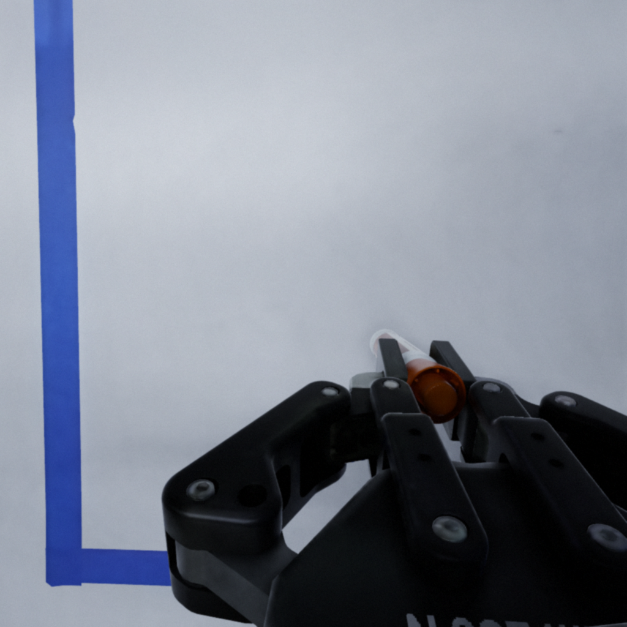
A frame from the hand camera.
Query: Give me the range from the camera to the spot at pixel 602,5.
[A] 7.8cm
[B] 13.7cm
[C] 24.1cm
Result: [C]
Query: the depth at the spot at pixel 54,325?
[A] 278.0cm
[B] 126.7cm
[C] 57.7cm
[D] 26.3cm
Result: [D]
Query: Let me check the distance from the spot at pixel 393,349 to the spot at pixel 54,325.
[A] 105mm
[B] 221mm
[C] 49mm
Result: [B]
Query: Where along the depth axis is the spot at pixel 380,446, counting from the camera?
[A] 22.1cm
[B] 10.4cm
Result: [B]
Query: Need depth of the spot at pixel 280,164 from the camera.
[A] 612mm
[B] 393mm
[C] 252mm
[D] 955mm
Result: [C]
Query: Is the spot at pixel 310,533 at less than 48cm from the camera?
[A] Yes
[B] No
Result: [A]
